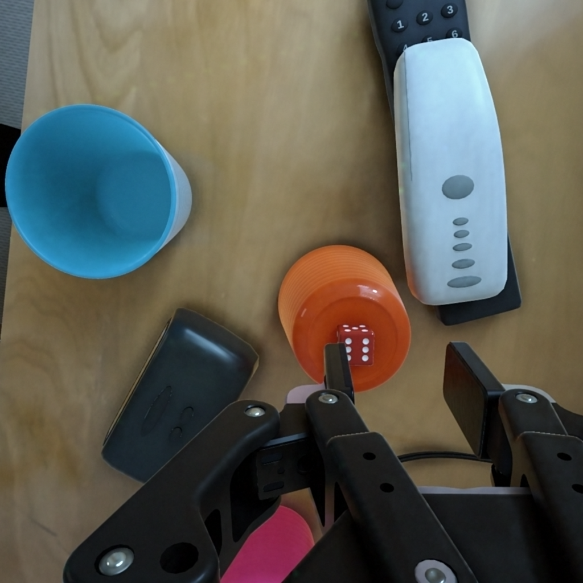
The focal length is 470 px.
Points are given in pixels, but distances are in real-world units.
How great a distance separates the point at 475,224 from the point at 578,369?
151 millimetres

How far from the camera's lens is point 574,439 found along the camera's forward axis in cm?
9.5

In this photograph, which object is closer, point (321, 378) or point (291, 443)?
point (291, 443)

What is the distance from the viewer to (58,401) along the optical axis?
1.051 ft

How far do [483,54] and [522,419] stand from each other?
0.249 metres

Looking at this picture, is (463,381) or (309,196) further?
(309,196)

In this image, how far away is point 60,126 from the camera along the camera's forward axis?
0.708 ft

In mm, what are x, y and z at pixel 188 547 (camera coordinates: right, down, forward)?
(-17, 42, 76)

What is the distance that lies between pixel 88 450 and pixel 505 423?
298 mm

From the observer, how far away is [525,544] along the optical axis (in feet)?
0.255

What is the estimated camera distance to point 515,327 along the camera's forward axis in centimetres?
30.9

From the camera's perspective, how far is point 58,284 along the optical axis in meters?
0.306

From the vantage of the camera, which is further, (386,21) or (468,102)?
(386,21)

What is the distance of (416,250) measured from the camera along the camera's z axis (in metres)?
0.245

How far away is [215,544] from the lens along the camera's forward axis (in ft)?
0.324

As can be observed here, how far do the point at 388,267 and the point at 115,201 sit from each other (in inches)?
6.96

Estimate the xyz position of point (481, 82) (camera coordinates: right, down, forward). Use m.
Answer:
(0.093, -0.102, 0.230)
